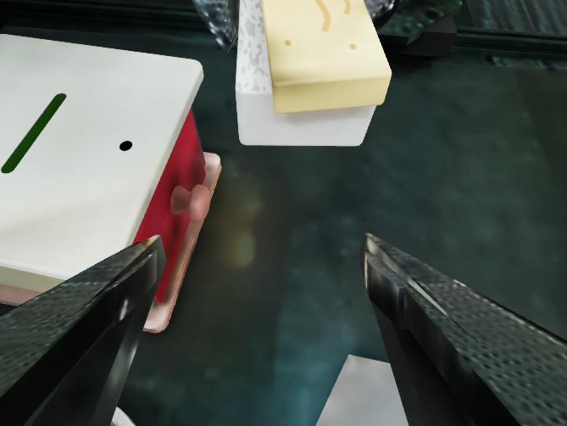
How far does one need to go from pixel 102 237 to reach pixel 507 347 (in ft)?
0.519

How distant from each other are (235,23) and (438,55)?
331mm

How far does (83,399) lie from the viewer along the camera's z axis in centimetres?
7.2

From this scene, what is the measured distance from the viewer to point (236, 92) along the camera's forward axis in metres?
0.088

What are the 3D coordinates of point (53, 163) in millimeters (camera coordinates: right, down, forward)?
(-119, -26, 182)

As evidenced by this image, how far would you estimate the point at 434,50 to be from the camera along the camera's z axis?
36.8cm

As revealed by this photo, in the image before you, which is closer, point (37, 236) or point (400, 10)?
point (37, 236)

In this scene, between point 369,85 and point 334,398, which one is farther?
point 334,398

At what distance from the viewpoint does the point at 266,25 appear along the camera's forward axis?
85 millimetres

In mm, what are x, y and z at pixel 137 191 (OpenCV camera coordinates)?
(-72, -11, 176)

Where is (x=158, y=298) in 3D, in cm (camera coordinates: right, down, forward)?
(-8.3, 5.6, 23.8)

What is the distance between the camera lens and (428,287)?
71mm

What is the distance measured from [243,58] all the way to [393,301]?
6.9cm

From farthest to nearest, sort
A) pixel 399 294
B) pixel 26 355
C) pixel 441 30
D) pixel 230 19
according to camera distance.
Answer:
pixel 441 30, pixel 230 19, pixel 399 294, pixel 26 355

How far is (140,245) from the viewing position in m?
0.089

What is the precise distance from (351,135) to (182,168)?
16.4cm

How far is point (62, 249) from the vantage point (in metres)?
0.159

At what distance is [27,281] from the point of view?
226 mm

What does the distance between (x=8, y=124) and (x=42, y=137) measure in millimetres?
24

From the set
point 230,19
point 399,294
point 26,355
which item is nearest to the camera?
point 26,355

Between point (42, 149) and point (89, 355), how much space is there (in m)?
0.154

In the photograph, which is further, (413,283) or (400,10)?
(400,10)

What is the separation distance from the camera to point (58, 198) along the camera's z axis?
17.2 cm
